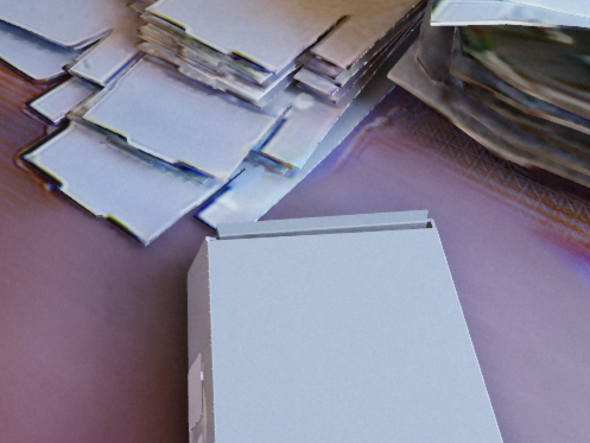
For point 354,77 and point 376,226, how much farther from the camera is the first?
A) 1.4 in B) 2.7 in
B
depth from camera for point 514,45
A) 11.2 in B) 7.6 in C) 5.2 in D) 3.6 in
A
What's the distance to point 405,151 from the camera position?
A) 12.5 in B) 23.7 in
A
